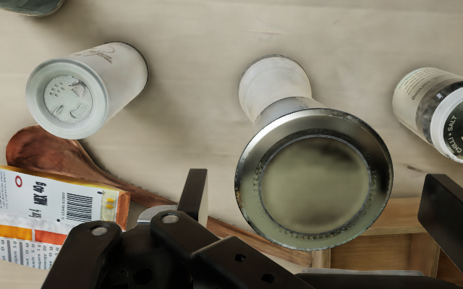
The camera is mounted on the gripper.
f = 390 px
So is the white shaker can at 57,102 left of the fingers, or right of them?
left
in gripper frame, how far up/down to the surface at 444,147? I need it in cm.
down 1.9 cm
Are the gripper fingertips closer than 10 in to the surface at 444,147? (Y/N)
Y
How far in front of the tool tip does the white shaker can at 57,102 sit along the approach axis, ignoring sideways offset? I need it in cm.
7.2 cm
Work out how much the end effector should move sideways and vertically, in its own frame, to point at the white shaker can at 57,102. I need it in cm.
left 13.9 cm and up 1.6 cm
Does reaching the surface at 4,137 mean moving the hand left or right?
left
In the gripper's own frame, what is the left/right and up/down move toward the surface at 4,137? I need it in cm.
left 24.6 cm and down 4.4 cm
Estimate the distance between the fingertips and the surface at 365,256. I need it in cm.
25.6 cm
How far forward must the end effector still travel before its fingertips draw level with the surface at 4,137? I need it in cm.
18.1 cm
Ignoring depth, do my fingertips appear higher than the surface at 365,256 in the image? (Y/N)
Y
